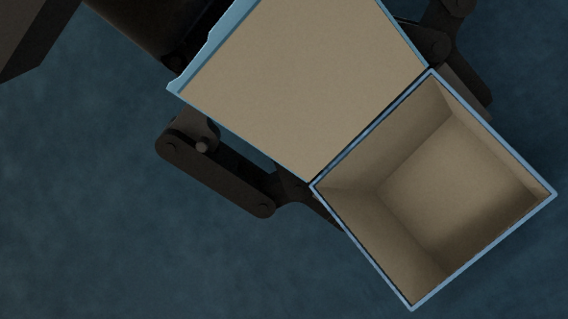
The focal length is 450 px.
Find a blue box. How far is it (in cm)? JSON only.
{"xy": [417, 192], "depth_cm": 26.0}
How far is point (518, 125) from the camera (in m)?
0.262
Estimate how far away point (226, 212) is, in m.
0.338
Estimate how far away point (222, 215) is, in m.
0.339
